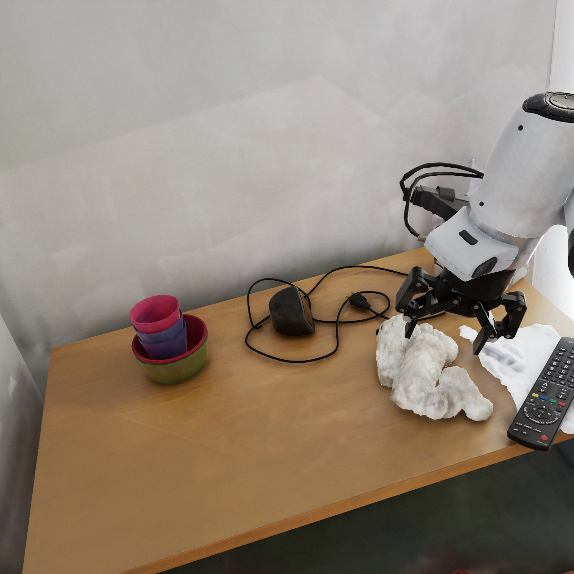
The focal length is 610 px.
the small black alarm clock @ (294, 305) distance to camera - 98.1cm.
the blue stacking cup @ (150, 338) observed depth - 90.3cm.
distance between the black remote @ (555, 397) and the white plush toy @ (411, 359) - 18.2cm.
